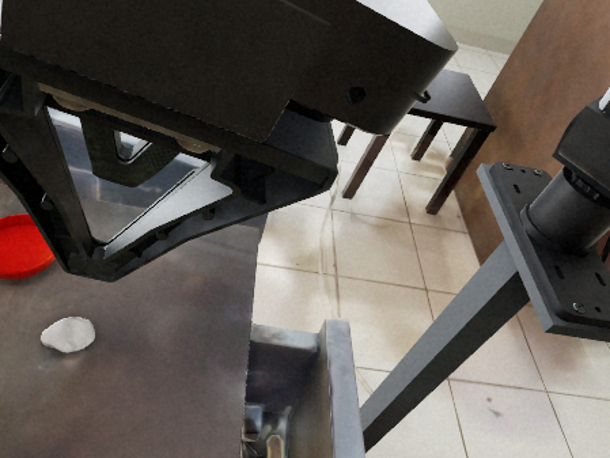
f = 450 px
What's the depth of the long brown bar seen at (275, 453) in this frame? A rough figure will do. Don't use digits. thirty-nine centimetres
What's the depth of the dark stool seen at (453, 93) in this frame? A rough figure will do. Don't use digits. one hundred fifty-six centimetres
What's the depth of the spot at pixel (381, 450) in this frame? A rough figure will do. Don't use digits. one hundred ten centimetres
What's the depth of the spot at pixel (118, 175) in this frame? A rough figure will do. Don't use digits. fifteen centimetres
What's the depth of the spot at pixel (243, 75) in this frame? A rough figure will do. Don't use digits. five centimetres
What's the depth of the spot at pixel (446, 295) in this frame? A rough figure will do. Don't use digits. one hundred fifty centimetres
